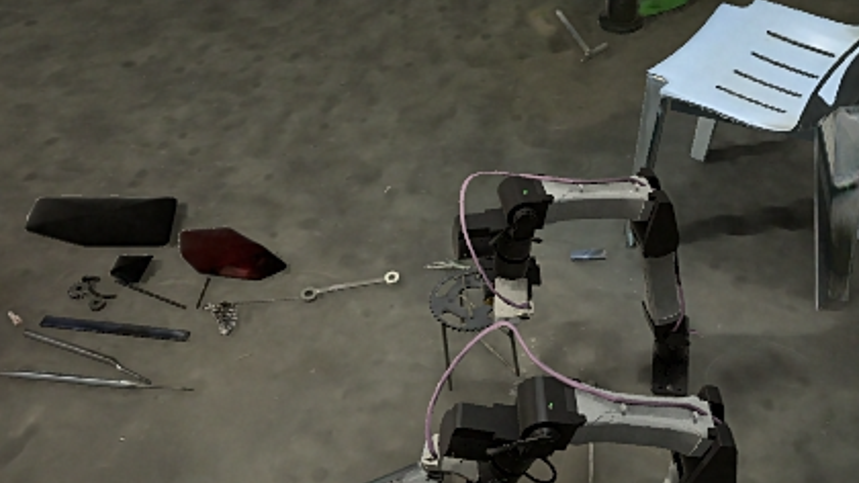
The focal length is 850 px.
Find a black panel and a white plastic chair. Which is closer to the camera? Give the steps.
Black panel: pixel (66, 213), depth ≈ 205.9 cm
White plastic chair: pixel (843, 160), depth ≈ 158.5 cm
Comparison: 158.5 < 205.9
Closer: white plastic chair
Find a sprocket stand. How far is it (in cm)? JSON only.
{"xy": [448, 308], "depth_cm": 156.6}
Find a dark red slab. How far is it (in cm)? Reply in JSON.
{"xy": [211, 250], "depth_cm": 194.0}
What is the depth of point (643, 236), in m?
1.406
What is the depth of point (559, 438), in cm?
100.0
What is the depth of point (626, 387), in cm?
166.2
